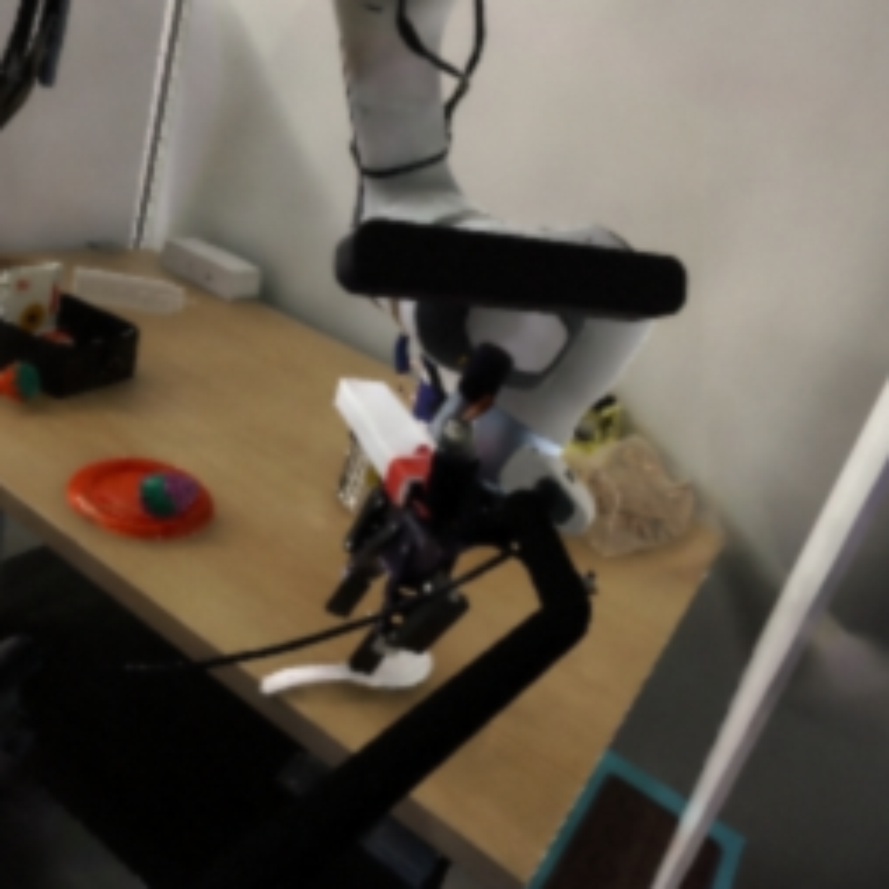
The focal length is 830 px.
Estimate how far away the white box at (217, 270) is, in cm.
155.7
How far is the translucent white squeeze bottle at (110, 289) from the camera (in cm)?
122.9
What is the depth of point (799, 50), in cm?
102.5
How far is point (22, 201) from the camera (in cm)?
139.8
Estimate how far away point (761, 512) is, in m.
1.15
